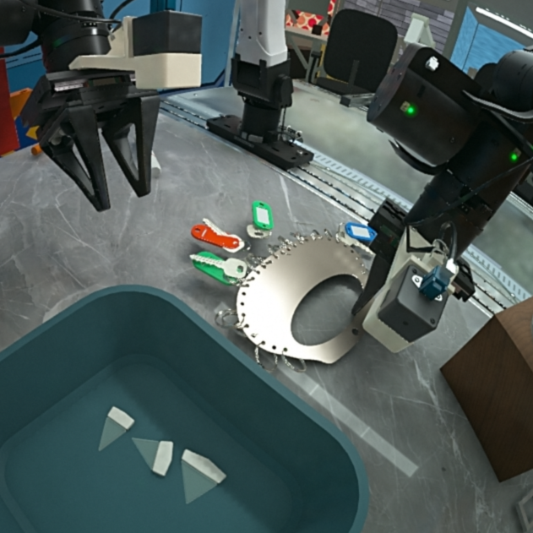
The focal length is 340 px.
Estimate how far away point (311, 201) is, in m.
0.444
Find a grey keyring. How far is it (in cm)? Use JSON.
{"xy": [268, 297], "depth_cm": 29.0}
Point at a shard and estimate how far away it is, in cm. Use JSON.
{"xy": [155, 448], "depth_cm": 20.3}
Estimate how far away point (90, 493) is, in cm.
17.6
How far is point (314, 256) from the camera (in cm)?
33.3
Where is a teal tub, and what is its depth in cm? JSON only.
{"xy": [42, 493], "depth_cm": 16.8}
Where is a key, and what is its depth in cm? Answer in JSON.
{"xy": [215, 239], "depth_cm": 32.6}
